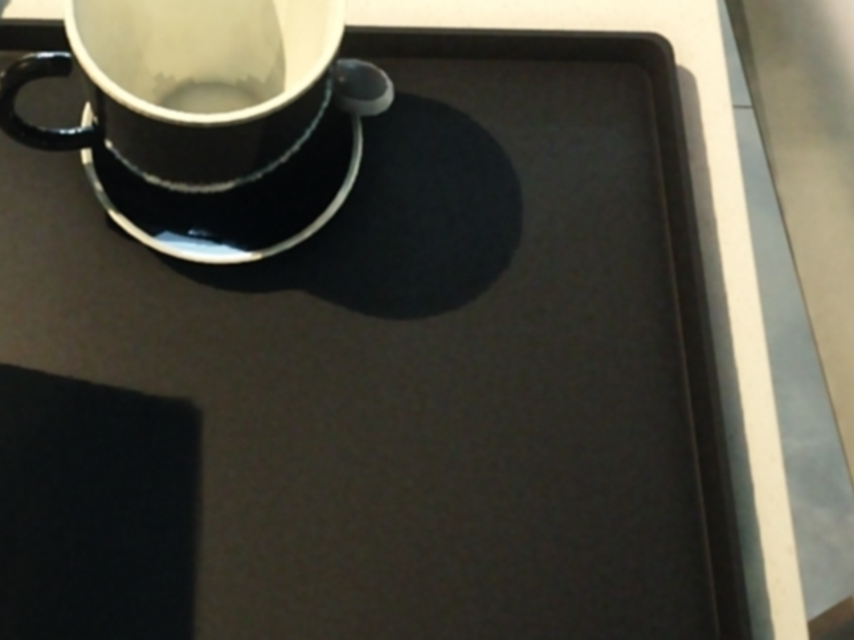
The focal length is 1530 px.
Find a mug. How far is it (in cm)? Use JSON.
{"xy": [237, 96], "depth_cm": 56.7}
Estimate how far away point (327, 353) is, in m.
0.538
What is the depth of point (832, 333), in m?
0.599
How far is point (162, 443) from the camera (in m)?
0.518
